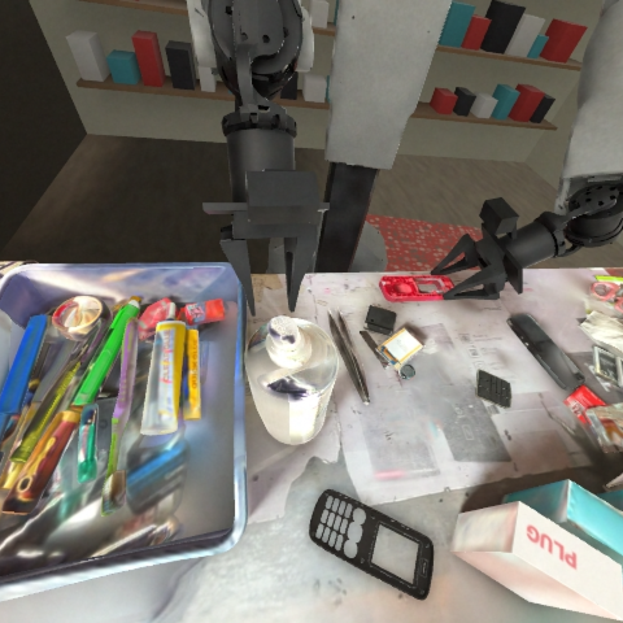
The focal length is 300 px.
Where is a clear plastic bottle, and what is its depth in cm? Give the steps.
Pixel: (297, 403)
Opposite edges: (251, 391), (337, 370)
Size in pixels = √((337 − 251)² + (391 − 370)²) = 89 px
Physical size ≈ 6.6 cm
Depth = focal length × physical size / size in pixels = 300 × 6.6 / 89 = 22.2 cm
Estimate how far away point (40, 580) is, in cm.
18.5
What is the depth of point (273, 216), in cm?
18.6
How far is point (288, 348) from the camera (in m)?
0.20
